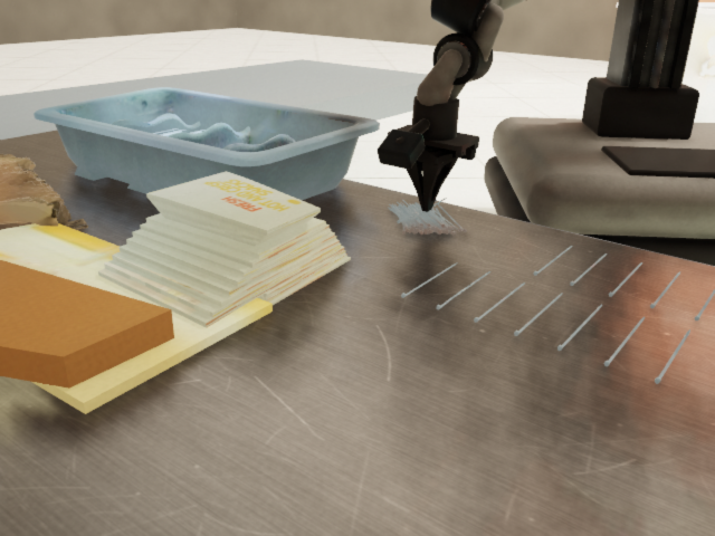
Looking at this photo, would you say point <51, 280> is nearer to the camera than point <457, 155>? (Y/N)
Y.
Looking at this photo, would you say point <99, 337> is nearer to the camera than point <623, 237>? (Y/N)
Y.
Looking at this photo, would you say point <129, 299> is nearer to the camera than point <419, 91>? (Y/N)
Y.
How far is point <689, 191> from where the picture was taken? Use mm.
About 927 mm.
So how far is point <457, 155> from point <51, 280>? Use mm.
About 468 mm.
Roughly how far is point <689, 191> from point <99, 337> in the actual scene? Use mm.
About 788 mm.
